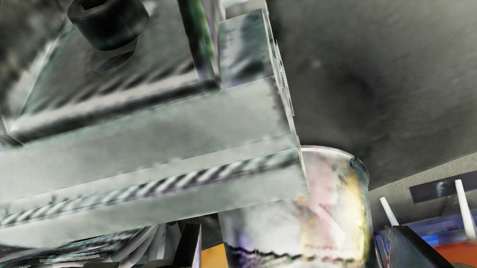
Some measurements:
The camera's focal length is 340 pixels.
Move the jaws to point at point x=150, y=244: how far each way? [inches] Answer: 2.9 inches to the left / 0.7 inches down
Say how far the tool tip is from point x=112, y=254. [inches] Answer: 3.8 inches
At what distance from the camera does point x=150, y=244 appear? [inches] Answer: 7.4 inches
